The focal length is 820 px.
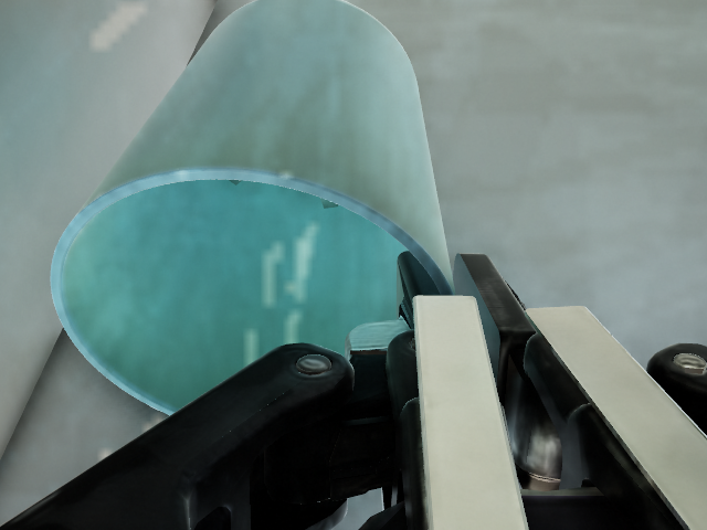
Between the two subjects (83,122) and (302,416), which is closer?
(302,416)

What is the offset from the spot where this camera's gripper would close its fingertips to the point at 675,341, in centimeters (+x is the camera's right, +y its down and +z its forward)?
(5.7, 1.2, 2.3)

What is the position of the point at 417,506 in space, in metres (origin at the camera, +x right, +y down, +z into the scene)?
(0.007, 0.025, 0.086)

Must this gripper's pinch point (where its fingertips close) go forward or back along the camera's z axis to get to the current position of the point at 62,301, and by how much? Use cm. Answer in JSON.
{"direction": "back", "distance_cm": 1.8}

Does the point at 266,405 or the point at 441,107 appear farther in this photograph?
the point at 441,107

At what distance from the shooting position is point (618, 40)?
0.261 metres

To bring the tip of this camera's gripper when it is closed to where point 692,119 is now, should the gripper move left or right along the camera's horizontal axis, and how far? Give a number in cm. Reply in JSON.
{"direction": "right", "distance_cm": 7.9}

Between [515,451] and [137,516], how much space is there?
6.8 centimetres

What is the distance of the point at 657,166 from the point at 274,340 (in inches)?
4.59

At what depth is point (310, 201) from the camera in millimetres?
222

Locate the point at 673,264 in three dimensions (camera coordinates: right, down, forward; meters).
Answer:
(0.080, 0.000, 0.209)

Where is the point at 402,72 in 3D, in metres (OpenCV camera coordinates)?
(0.011, -0.043, 0.184)

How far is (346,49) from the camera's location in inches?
6.71

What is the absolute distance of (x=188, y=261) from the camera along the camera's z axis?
0.197 metres

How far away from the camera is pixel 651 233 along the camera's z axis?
21.5 centimetres

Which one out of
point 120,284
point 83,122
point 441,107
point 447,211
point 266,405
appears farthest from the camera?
point 441,107

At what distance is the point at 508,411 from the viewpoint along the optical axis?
139 mm

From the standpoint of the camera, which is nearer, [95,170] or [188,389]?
[188,389]

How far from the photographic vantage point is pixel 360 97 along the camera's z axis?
15.8 cm

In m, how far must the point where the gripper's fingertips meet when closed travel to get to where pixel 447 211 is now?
0.053

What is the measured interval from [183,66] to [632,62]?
0.139 meters

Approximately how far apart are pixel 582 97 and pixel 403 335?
0.477ft

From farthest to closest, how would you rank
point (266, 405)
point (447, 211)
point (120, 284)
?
point (447, 211)
point (120, 284)
point (266, 405)

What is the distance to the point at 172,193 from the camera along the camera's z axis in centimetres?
19.6

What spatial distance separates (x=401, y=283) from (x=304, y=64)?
0.152ft

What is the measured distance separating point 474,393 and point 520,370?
34mm

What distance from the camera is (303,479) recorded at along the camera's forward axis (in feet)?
0.399
